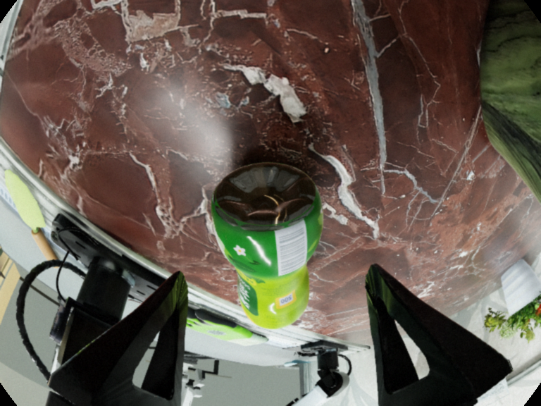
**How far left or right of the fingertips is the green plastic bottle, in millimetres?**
left 2

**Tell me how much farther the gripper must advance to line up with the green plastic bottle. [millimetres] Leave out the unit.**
12

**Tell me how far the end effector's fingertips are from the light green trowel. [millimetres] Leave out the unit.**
307

